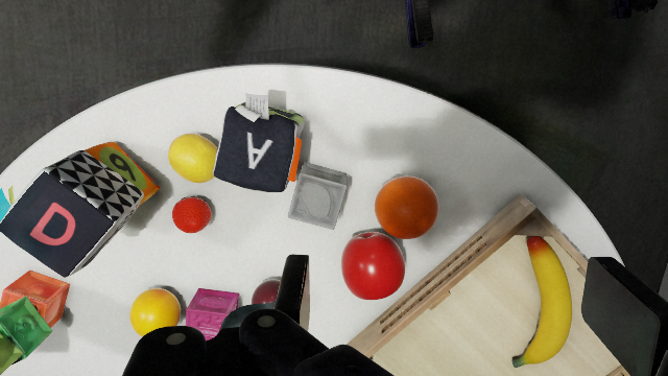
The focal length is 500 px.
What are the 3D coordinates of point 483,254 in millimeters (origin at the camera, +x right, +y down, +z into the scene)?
(169, 75, 570)

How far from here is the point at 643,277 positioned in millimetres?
1431

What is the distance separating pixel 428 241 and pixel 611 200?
38.55 inches

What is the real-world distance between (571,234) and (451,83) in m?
0.747

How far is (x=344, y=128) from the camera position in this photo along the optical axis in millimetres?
587

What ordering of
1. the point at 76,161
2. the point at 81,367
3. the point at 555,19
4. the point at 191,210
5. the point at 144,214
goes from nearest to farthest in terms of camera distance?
1. the point at 76,161
2. the point at 191,210
3. the point at 144,214
4. the point at 81,367
5. the point at 555,19

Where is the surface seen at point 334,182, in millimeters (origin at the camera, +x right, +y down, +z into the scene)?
(1, -6, 549)

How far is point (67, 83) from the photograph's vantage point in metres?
1.310

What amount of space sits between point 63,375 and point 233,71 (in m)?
0.482

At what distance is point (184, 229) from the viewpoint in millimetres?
580

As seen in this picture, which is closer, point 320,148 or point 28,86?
point 320,148

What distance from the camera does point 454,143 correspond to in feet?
1.931

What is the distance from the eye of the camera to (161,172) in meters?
0.607

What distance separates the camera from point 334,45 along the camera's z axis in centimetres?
127.0

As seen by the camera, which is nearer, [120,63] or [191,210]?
[191,210]

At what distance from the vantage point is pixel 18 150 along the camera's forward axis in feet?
4.475

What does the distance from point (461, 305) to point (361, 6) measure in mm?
851
